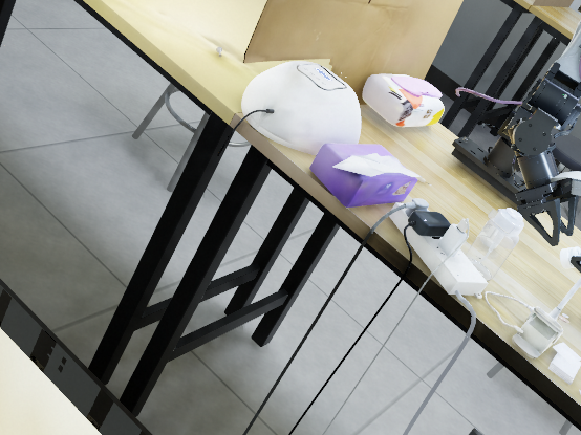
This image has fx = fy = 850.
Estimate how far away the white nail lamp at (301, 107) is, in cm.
149.7
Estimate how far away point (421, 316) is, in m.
2.678
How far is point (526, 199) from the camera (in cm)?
138.1
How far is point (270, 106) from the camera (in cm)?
140.4
